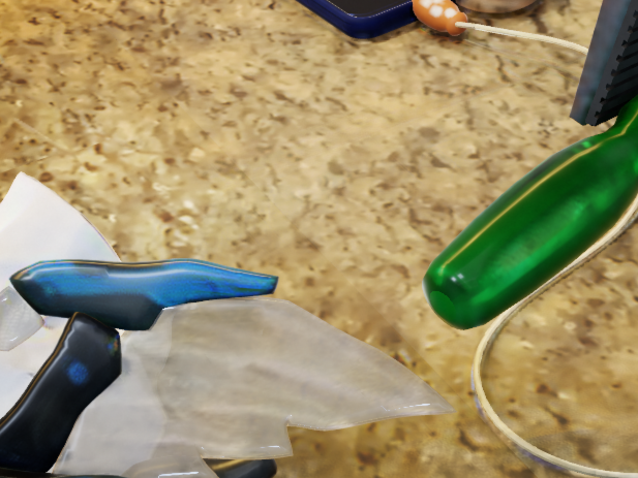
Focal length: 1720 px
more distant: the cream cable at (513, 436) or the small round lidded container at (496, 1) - The small round lidded container
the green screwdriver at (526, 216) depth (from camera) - 40 centimeters
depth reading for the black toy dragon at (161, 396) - 46 centimeters
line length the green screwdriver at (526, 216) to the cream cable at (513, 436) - 20 centimeters
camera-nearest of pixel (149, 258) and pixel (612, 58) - Pixel (612, 58)
